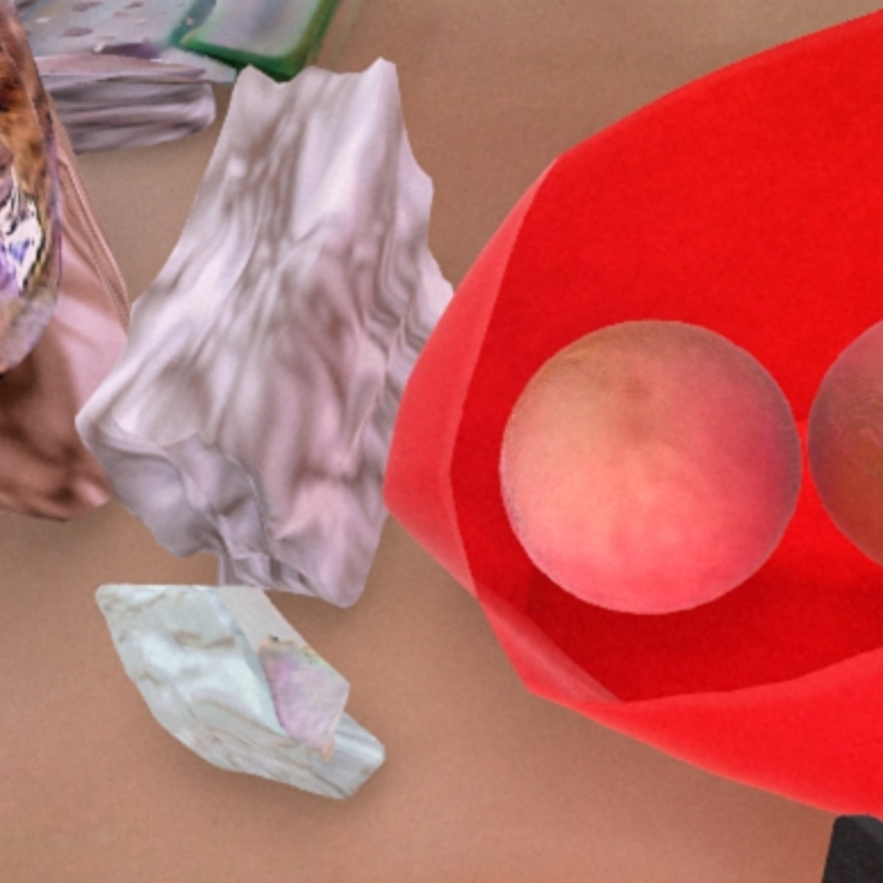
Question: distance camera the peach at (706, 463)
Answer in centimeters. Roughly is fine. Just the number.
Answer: 26

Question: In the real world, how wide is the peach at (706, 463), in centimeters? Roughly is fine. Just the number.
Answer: 6

